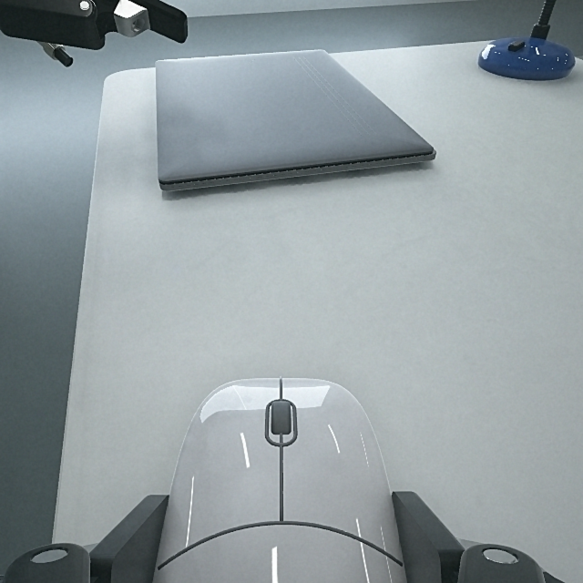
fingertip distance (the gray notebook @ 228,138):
11.7 inches.
